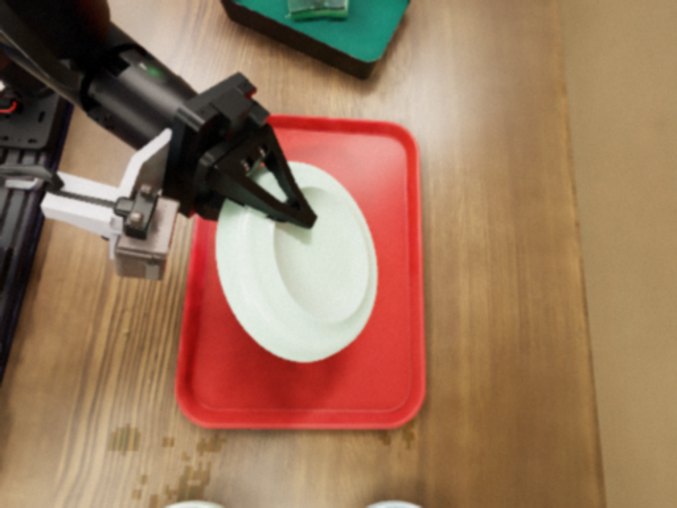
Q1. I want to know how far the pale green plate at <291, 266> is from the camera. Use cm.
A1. About 21 centimeters

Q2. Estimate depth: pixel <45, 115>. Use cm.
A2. About 36 centimeters

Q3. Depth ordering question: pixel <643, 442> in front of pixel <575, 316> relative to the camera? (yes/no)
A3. Yes

